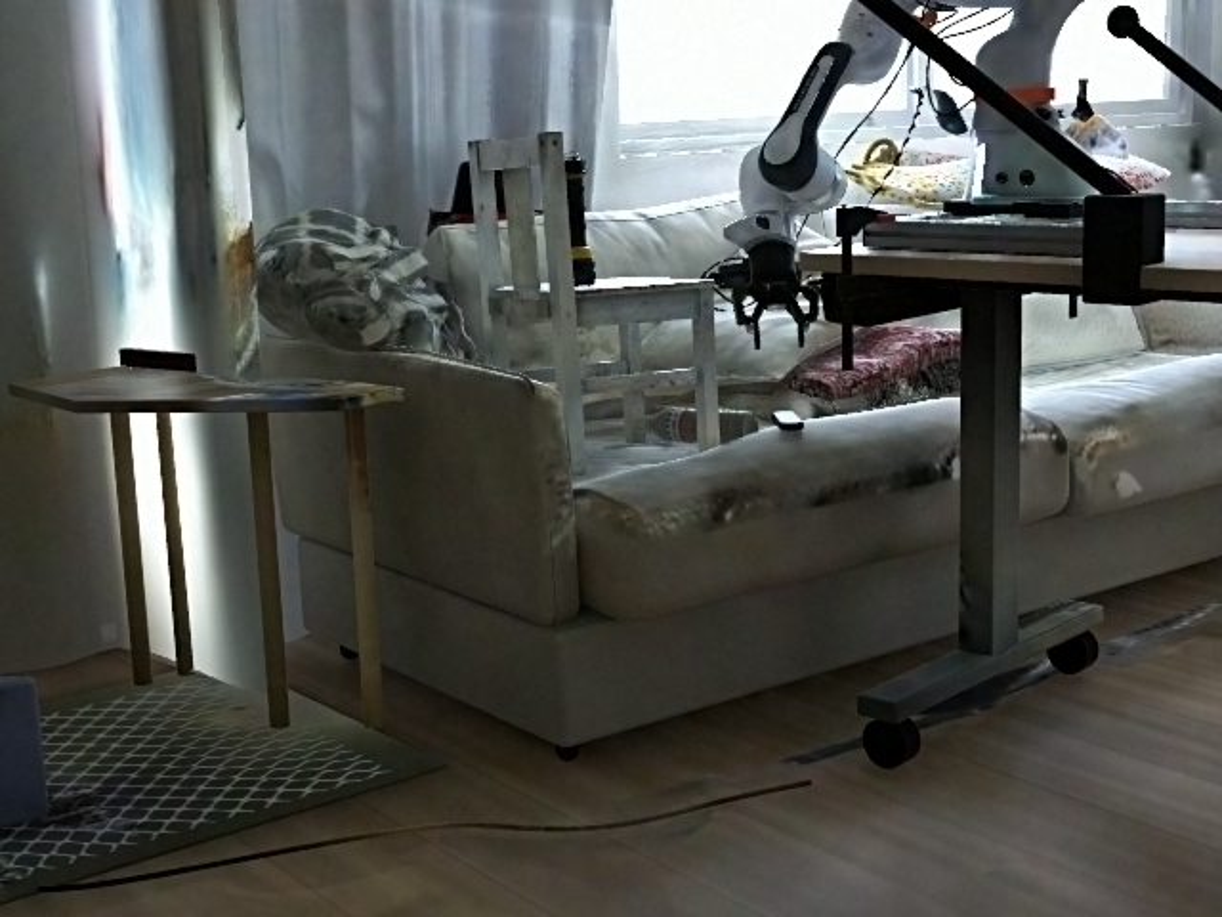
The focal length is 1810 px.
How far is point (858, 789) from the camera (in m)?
2.572
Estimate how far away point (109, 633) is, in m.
3.300
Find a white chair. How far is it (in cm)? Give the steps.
Position in the image: (552, 300)
Opposite edges: (483, 310), (713, 291)
Size in pixels = sqrt((713 - 483)^2 + (310 - 291)^2) = 231 px
Real size ≈ 38.0 cm
Distance = focal length * real size / size in pixels = 1810 * 38.0 / 231 = 297.7 cm
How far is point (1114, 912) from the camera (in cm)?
217.1
